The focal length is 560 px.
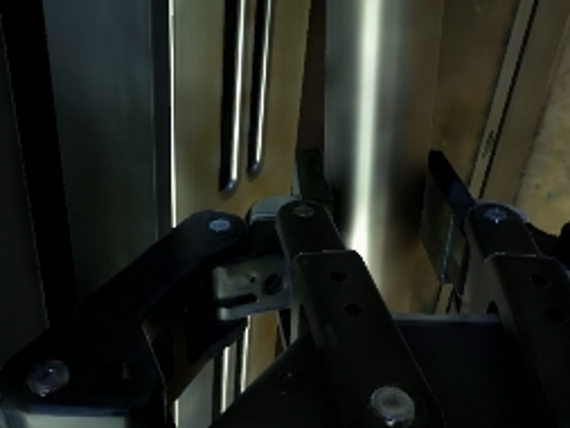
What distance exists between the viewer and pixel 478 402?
8.4 cm

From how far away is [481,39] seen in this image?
44.8 centimetres

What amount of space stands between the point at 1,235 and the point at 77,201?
0.081 feet

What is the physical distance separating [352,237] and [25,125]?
141mm

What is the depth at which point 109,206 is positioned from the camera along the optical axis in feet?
0.551

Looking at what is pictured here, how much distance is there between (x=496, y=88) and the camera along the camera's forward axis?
58.4 cm

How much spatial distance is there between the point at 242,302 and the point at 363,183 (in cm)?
4.1

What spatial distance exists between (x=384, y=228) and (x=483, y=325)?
4.8 centimetres

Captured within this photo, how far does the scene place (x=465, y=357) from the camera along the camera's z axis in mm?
92

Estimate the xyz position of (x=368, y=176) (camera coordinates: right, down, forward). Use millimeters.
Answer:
(20, -9, 135)

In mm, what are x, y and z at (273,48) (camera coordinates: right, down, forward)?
(-4, -50, 166)

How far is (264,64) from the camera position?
0.167 meters

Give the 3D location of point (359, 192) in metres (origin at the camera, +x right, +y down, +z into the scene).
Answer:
(0.018, -0.006, 0.138)

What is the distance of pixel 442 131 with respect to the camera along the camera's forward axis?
0.440 metres

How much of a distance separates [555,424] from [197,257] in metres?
0.063

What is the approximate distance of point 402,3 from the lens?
0.379 feet

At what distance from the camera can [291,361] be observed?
89 millimetres
